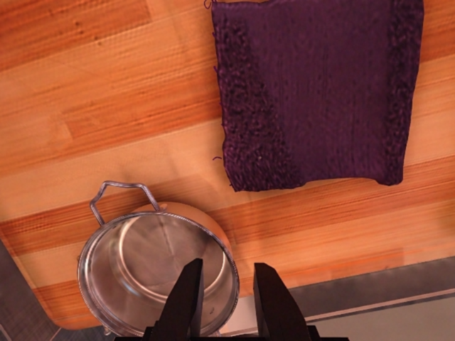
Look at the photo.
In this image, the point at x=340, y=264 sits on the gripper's right.
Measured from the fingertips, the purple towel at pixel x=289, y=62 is 12.8 centimeters away.
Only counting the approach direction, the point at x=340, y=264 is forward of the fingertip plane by 2.3 centimeters.
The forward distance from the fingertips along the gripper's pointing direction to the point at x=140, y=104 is 2.9 centimeters.
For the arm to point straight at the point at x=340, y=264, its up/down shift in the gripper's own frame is 1.1 centimeters down.
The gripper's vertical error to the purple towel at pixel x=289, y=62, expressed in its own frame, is 12.3 centimeters up.
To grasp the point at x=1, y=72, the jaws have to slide left.
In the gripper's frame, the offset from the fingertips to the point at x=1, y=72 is 13.8 centimeters to the left, 12.1 centimeters up and 3.2 centimeters forward.
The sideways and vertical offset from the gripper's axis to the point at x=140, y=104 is 5.5 centimeters to the left and 10.3 centimeters up.
